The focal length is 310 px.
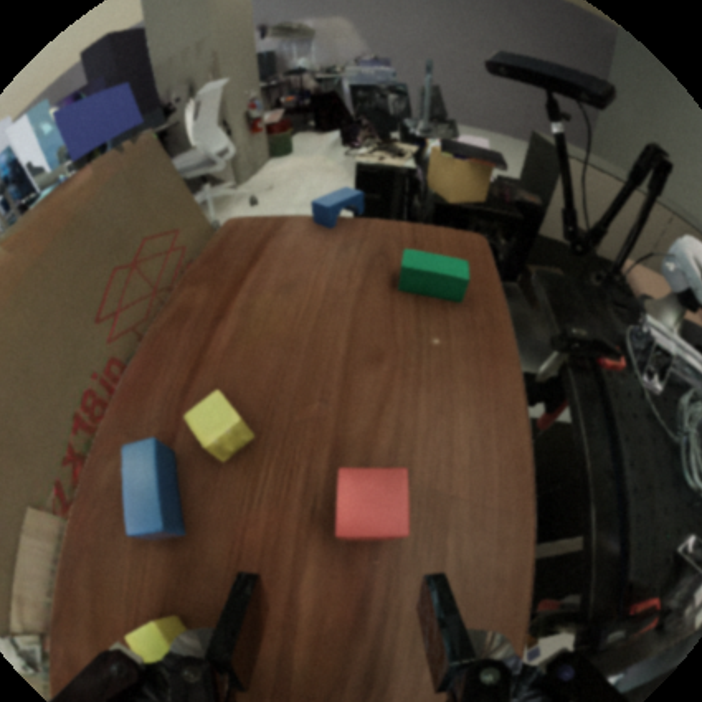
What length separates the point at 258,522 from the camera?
0.511 ft

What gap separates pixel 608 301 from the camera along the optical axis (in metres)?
0.331

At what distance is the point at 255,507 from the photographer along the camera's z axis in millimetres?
161

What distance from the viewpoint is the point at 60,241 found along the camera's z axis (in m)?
0.165

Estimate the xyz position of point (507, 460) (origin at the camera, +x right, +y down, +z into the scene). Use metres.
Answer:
(0.106, 0.071, 0.177)

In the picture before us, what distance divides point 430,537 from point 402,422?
7.7 cm

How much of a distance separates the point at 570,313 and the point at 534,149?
60.92 inches

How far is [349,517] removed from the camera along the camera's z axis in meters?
0.107

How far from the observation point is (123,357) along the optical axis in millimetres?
237

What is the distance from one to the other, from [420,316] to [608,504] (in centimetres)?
24.5

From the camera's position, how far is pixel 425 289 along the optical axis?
261 millimetres

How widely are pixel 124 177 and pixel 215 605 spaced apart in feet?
1.242

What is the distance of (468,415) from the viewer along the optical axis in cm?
19.8

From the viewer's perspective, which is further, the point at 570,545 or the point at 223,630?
the point at 570,545

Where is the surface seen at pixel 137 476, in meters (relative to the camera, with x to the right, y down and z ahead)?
(-0.128, 0.073, 0.141)

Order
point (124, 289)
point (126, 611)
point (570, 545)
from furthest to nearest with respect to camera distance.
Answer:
point (570, 545)
point (124, 289)
point (126, 611)

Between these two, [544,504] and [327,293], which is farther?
[544,504]
